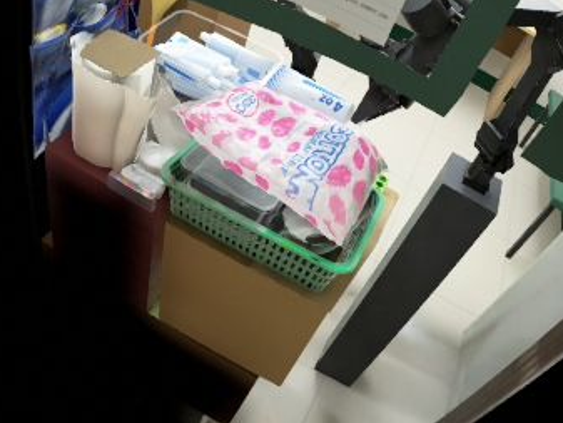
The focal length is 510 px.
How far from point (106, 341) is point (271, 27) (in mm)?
928

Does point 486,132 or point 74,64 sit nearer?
point 74,64

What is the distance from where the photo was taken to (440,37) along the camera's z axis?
676 mm

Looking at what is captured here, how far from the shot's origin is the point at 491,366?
151.1 centimetres

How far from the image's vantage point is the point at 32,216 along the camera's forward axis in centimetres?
98.2

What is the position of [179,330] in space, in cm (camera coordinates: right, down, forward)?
(-20.1, 22.8, 96.3)

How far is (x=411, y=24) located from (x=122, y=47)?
1.410 feet

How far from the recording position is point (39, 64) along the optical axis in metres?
0.714

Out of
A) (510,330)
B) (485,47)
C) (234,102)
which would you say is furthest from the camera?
(510,330)

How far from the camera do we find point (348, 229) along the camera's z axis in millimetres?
675

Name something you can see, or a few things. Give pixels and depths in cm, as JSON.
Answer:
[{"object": "green basket", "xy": [259, 251], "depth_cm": 74.3}, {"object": "brown shipping carton", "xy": [246, 300], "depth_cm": 80.6}]

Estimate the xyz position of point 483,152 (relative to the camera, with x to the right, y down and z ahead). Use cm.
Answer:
(43.0, -12.9, 102.9)

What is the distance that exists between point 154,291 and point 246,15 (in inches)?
24.20

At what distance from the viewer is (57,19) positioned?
0.698 metres

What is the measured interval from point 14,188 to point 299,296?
0.636 m

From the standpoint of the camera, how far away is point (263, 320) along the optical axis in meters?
0.821

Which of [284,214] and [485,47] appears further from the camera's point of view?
[284,214]

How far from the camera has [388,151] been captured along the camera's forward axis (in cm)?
267.0
